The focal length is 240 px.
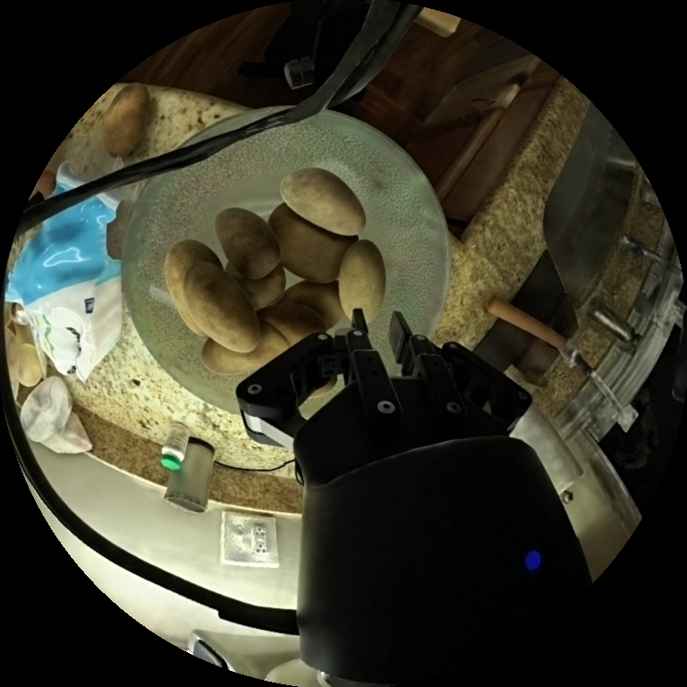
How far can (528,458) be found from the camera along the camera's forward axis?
0.04 m

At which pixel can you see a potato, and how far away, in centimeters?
(358, 272), 20.5 centimeters

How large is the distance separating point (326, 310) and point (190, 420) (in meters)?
0.35

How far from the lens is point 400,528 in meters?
0.03

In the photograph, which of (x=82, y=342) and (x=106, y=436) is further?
(x=106, y=436)

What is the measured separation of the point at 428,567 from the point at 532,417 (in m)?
0.67

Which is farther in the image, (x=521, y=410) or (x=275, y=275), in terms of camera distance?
(x=275, y=275)

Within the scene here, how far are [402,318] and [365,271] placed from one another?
72 millimetres

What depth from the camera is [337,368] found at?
125 millimetres

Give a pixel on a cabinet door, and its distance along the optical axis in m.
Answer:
[437, 162], 0.493 m

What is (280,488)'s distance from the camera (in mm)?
504

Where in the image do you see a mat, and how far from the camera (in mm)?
[545,277], 324 mm

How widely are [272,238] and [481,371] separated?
0.573 ft

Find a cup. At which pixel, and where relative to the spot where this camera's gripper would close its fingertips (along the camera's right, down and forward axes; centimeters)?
(184, 491), offset (-30.6, 27.9, 13.0)

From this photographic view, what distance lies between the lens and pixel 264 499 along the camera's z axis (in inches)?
17.99

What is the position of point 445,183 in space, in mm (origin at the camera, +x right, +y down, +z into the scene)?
(231, -361, 420)

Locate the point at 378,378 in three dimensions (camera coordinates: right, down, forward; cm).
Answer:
(1.3, 1.3, 8.7)

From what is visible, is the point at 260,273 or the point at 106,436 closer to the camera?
the point at 260,273

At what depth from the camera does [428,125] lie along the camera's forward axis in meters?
0.63

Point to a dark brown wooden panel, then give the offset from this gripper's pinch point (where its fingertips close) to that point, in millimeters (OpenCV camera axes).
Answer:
(448,108), offset (392, -912, 375)

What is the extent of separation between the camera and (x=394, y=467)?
4.0 cm

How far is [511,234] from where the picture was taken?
0.909 ft
